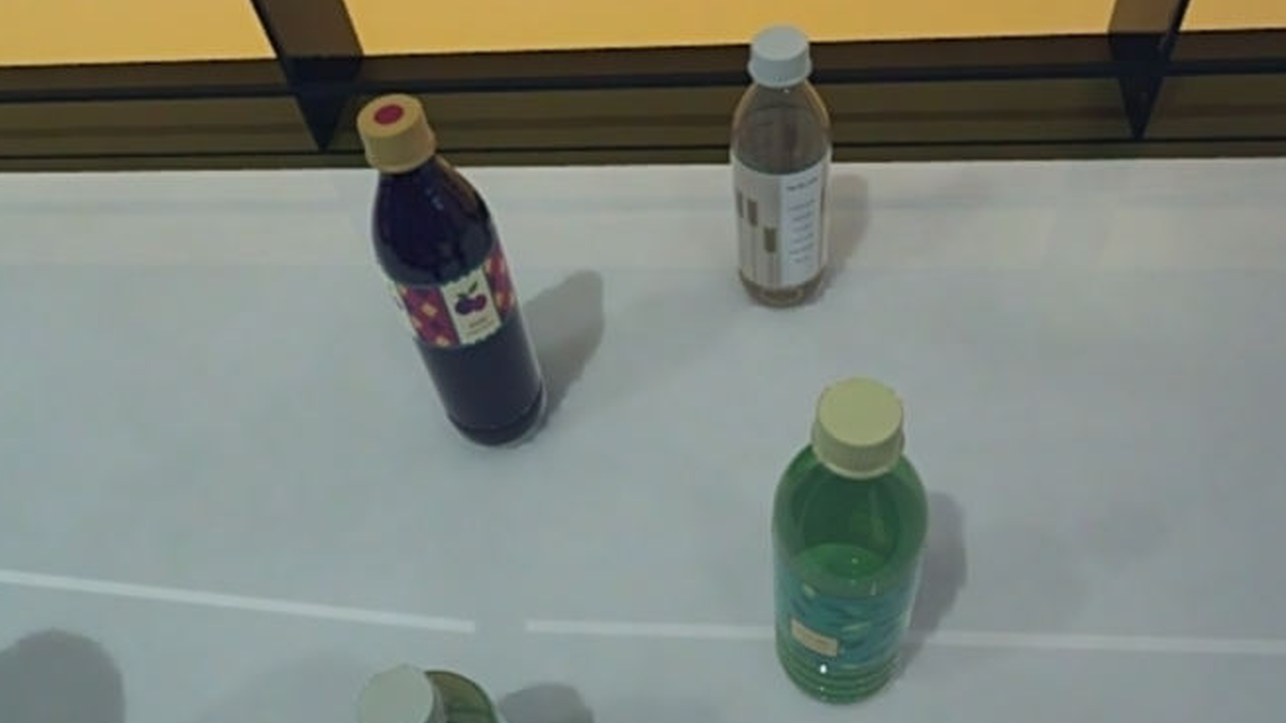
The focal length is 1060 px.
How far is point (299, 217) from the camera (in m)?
0.789
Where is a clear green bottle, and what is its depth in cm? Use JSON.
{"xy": [837, 521], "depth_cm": 39.0}
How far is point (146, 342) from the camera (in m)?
0.729
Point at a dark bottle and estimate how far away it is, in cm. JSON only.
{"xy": [436, 234], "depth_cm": 50.3}
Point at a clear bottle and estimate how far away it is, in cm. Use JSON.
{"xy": [782, 156], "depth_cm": 57.4}
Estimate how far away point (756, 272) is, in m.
0.654
